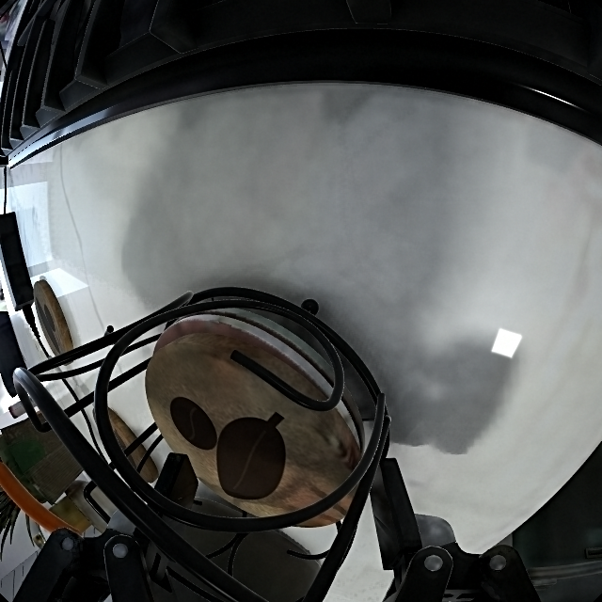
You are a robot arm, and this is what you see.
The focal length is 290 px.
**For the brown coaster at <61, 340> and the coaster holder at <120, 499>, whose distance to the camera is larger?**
brown coaster

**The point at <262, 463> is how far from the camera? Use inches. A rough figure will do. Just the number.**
4

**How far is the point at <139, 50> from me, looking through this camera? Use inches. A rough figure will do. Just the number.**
3

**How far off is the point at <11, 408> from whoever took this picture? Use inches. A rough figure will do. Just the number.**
18

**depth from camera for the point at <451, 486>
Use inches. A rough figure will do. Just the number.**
4

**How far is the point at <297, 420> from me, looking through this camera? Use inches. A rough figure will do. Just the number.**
3

